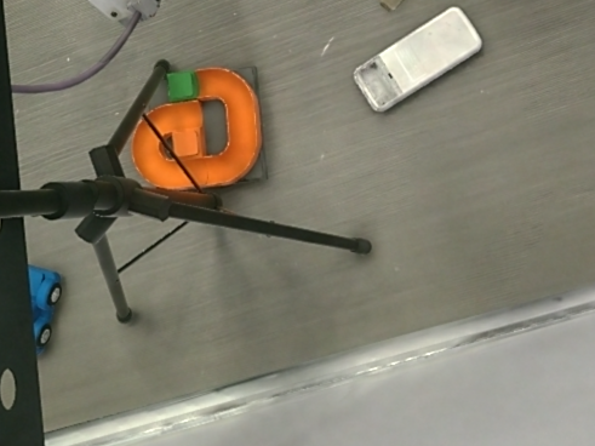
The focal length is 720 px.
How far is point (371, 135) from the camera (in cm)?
78.5
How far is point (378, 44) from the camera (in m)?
0.792
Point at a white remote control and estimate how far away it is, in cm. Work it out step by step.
Position in the image: (400, 78)
Edge pixels: (363, 94), (471, 24)
Span in pixels = √((471 - 363)² + (94 - 24)²) = 129 px
Actual span ≈ 13.5 cm
Distance = focal length × actual span / span in pixels = 720 × 13.5 / 129 = 75.3 cm
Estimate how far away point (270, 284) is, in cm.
78.9
